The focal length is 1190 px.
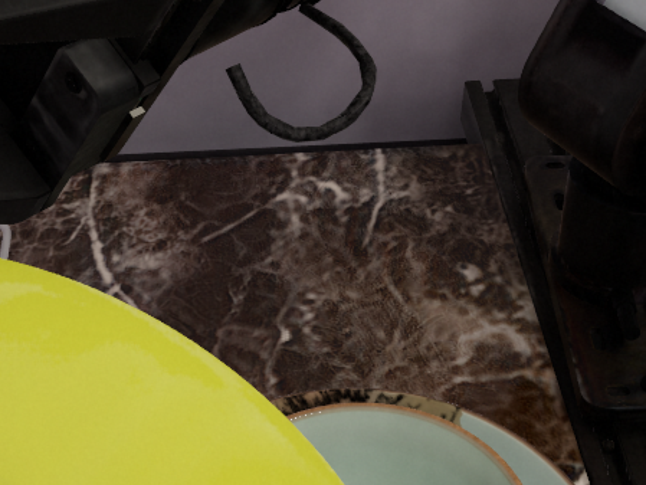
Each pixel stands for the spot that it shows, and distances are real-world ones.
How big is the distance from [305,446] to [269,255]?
0.55 metres

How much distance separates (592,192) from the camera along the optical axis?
566 mm

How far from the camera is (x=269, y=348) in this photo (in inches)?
23.44

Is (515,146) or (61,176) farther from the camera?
(515,146)

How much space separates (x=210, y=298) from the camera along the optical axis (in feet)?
2.05

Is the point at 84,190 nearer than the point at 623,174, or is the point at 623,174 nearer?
the point at 623,174

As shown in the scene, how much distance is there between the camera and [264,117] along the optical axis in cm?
35.4

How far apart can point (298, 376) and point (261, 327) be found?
0.133ft

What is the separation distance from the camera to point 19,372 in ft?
0.27

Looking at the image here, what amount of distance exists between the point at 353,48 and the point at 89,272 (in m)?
0.30

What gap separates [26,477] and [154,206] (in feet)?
2.05

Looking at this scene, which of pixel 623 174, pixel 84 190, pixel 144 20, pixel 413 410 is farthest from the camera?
pixel 84 190

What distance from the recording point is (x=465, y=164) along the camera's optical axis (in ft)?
2.36

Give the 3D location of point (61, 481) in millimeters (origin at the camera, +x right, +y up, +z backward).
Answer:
(-16, -14, -72)

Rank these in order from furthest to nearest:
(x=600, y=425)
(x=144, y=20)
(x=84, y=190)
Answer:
(x=84, y=190)
(x=600, y=425)
(x=144, y=20)

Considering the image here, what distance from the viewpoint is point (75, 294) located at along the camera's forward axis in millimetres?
100

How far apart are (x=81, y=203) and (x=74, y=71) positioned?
377 millimetres

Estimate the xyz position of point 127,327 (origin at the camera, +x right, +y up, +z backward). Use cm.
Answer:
(-1.6, -0.7, -9.7)

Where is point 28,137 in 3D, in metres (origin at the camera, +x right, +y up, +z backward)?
(-0.086, 0.031, -0.356)

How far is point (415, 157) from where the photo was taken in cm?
72.5

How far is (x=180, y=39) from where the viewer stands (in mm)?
321

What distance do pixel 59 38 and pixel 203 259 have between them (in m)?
0.38
